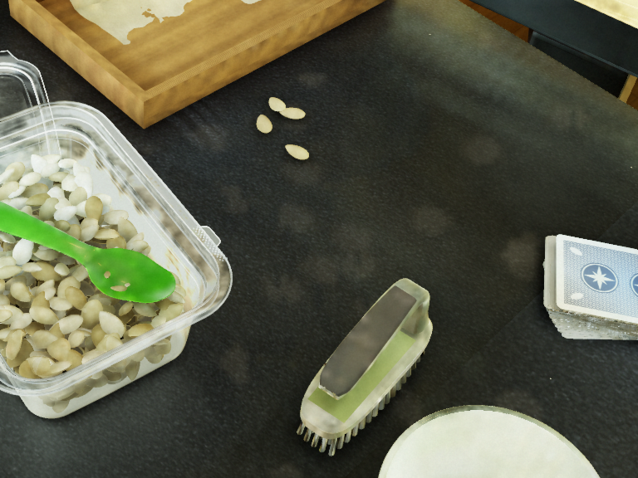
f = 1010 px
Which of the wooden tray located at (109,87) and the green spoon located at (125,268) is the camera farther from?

The wooden tray

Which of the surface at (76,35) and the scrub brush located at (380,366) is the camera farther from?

The surface at (76,35)

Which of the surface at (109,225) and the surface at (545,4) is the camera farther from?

The surface at (545,4)

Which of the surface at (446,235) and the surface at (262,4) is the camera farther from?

The surface at (262,4)

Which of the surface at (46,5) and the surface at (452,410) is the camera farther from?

The surface at (46,5)

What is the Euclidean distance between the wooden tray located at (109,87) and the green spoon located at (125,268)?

19.8 cm

